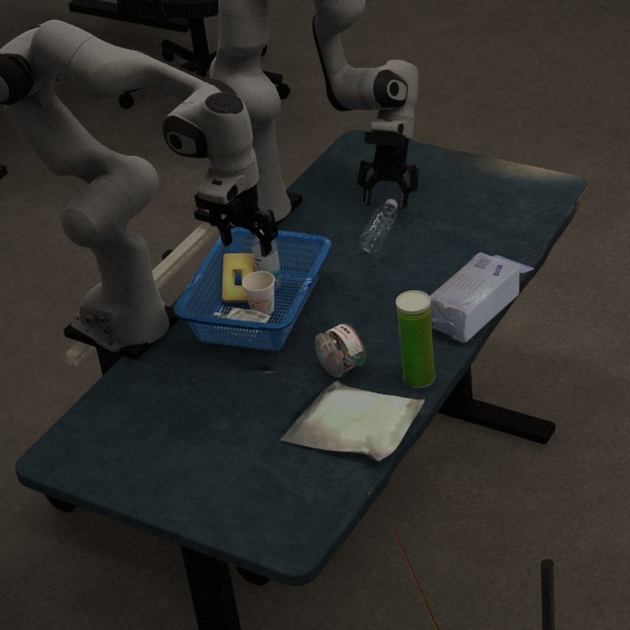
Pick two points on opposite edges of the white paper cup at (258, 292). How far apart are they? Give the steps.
Physical span: about 6.2 cm
Endpoints: (245, 292), (273, 293)
Span in pixels = sqrt((273 - 245)^2 + (293 - 292)^2) = 28 px
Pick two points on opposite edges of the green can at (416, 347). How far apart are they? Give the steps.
Physical span: about 6.6 cm
Endpoints: (400, 349), (433, 346)
Span in pixels = sqrt((433 - 400)^2 + (349 - 346)^2) = 33 px
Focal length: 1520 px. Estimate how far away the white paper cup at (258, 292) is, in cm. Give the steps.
Depth = focal length * physical span / span in pixels = 1520 * 6.2 / 28 = 336.6 cm
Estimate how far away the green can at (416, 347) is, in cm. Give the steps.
Depth = focal length * physical span / span in pixels = 1520 * 6.6 / 33 = 304.0 cm
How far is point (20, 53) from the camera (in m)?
2.965
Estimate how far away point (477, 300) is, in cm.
319.0
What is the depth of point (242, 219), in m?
2.953
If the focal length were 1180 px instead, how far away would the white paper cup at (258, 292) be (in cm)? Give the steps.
Depth = focal length * physical span / span in pixels = 1180 * 6.2 / 28 = 261.3 cm
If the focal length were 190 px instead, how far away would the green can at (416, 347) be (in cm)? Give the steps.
Depth = focal length * physical span / span in pixels = 190 * 6.6 / 33 = 38.0 cm
